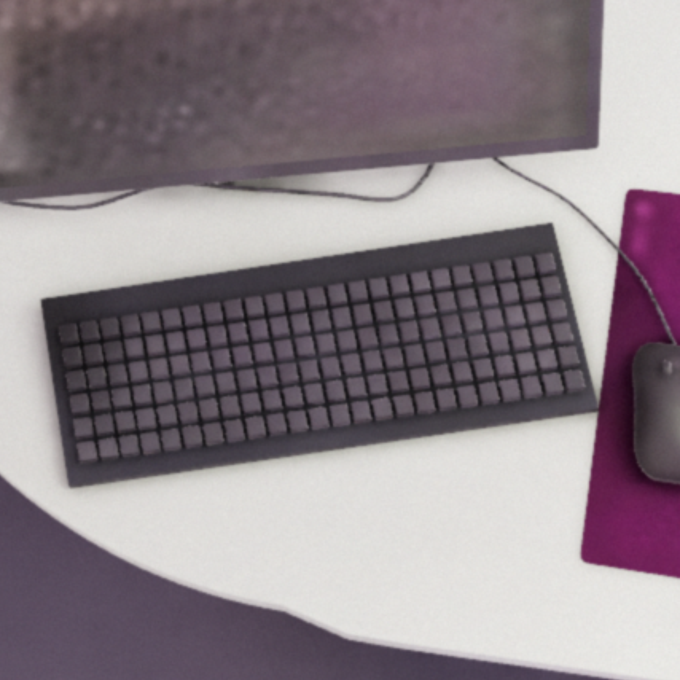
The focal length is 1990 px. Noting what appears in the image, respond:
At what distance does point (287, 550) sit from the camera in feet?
5.648

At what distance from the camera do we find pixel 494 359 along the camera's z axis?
1752 millimetres

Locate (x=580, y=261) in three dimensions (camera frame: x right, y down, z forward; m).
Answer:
(0.217, -0.070, 1.801)

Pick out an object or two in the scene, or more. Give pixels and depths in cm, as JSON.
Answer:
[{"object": "keyboard", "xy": [508, 347], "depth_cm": 175.4}]

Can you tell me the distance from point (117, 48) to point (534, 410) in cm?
47.7

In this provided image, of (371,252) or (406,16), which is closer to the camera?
(406,16)

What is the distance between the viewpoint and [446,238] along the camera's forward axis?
181.7 cm

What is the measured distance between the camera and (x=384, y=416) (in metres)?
1.741

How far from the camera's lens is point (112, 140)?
1742 mm

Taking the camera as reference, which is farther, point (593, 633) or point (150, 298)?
point (150, 298)

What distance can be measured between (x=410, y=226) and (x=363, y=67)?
195 mm

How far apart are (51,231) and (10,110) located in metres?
0.168

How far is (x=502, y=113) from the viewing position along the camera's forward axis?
1.732 meters

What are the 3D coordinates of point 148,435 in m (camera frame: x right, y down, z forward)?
(-0.168, 0.084, 1.747)

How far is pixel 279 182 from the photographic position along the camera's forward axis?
184.8 cm

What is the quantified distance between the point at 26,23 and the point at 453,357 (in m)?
0.470

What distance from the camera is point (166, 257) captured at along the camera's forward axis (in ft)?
5.995
